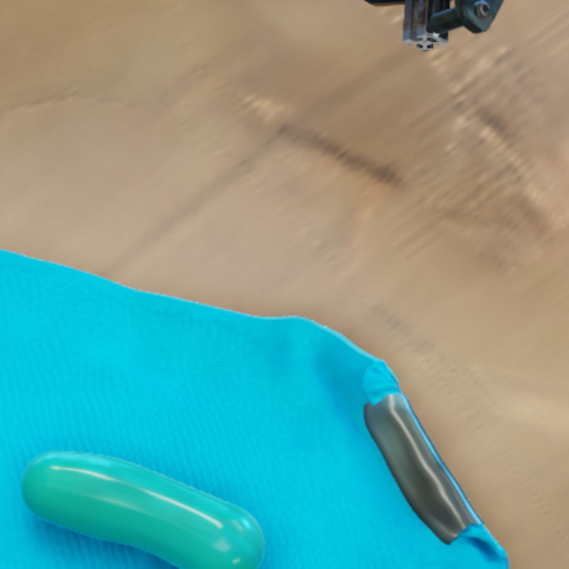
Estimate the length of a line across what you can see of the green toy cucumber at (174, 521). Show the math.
Physical span ≈ 7.5 cm
Edges: (24, 469), (264, 553)
Apparent span = √((264 - 24)² + (553 - 469)²) = 254 px
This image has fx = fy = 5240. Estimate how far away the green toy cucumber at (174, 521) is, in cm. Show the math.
Distance from the camera = focal length × physical span / apparent span = 5240 × 7.5 / 254 = 154.7 cm
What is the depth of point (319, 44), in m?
1.661
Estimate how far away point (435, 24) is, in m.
1.568
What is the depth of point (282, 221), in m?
1.623
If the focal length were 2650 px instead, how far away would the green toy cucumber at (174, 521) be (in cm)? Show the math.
Distance from the camera = focal length × physical span / apparent span = 2650 × 7.5 / 254 = 78.2 cm
